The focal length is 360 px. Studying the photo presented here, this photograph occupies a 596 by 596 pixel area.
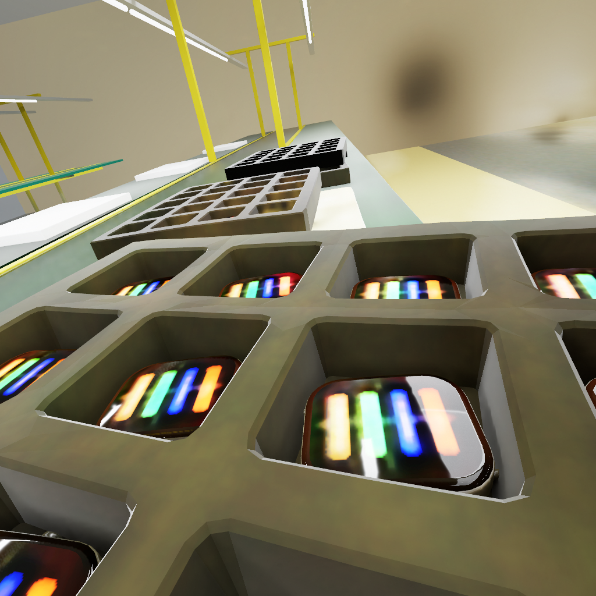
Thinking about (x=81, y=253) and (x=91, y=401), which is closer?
(x=91, y=401)

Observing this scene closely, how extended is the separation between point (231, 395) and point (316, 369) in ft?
0.129

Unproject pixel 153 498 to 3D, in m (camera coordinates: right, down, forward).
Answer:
(-0.032, 0.044, 0.079)

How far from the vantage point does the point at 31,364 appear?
16.0 cm

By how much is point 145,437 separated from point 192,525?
33mm

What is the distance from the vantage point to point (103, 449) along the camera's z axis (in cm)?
9.5

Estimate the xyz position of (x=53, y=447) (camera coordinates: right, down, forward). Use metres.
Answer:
(-0.067, 0.041, 0.098)

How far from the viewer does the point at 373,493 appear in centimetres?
7.2

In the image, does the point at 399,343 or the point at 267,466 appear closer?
the point at 267,466

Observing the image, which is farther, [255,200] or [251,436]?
[255,200]

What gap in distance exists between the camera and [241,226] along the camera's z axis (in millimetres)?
506

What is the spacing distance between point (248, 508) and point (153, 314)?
0.361ft

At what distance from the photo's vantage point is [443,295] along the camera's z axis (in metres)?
0.154

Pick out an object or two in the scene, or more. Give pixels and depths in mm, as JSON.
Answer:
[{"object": "tray", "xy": [331, 173], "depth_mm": 909}]

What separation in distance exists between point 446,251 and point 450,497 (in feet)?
0.455

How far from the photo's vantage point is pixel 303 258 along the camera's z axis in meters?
0.211

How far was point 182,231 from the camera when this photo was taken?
0.523m

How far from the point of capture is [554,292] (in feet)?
0.466
